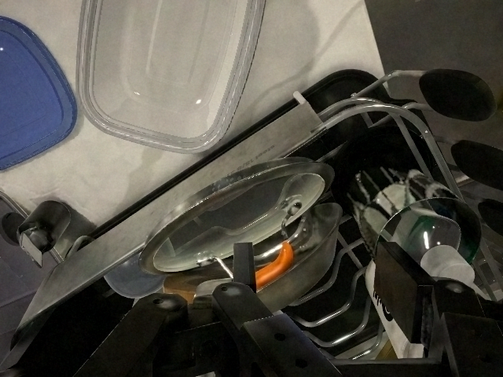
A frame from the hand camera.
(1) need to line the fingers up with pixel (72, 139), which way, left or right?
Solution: left
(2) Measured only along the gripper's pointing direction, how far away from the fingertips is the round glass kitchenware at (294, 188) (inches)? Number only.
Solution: 3.9
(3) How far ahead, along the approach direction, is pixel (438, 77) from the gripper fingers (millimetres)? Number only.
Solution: 112
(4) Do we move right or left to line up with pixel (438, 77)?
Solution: right
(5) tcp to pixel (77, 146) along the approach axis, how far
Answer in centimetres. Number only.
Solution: 23.7
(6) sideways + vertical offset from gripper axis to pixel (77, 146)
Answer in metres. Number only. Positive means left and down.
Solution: +0.173, -0.016
